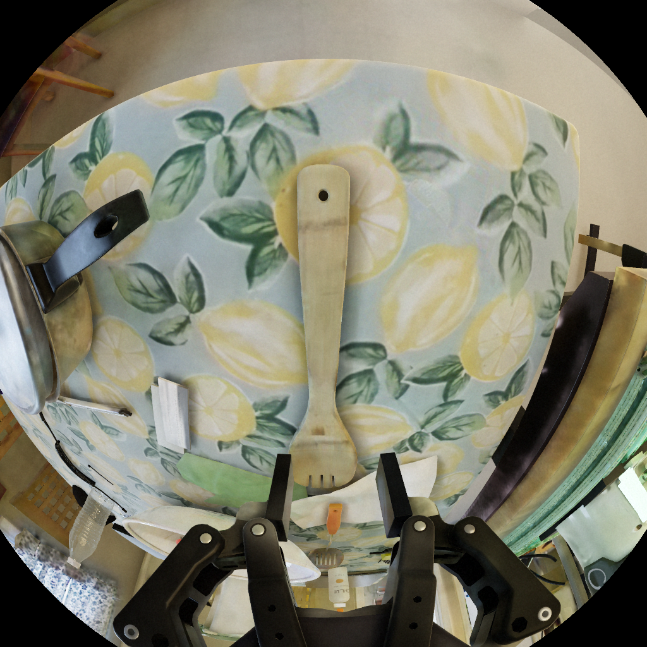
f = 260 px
Lining up the fingers on the pot at (63,309) means moving them 190 mm to the left and 75 mm up.
The arm's lateral step to align the jaws with the wooden spatula at (318,247) is 8 mm to the left.
The estimated depth of the green mat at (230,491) from the camera is 262 mm.
